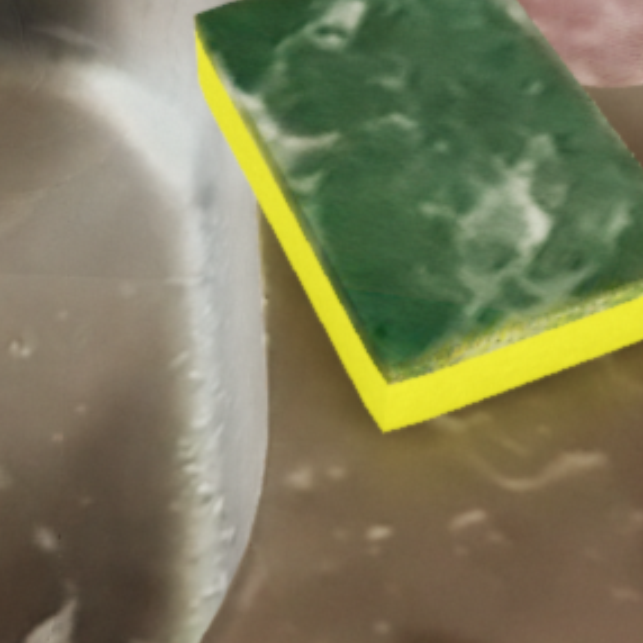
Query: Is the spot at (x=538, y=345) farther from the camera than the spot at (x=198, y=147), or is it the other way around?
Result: spot at (x=198, y=147)
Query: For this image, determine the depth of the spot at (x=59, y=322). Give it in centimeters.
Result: 43
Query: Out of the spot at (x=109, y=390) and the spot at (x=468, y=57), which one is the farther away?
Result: spot at (x=109, y=390)
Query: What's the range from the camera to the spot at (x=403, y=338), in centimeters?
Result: 28
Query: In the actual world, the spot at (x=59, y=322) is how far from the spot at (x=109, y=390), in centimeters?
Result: 3
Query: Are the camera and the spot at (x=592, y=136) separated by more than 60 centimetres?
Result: No
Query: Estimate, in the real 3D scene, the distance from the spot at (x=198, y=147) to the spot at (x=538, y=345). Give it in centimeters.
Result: 20
